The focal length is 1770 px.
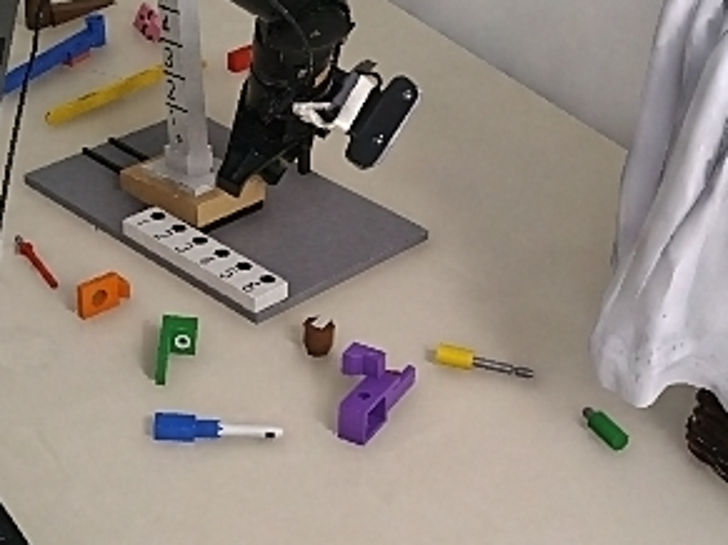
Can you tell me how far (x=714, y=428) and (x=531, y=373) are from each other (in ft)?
0.49

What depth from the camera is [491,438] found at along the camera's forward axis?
1.22 metres

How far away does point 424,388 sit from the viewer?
1.27 meters

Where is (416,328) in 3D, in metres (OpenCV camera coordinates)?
(0.039, 0.042, 1.336)

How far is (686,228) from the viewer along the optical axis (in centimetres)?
108.7

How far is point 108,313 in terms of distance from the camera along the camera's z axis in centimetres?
133.8

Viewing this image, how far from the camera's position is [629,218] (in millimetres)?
1186

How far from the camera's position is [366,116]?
1.27 meters

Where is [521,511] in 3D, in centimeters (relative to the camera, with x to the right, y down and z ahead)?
(10.2, 15.5, 115.7)

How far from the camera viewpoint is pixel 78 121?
63.41 inches

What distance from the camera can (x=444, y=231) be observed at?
1.46m

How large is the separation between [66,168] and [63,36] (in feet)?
1.00
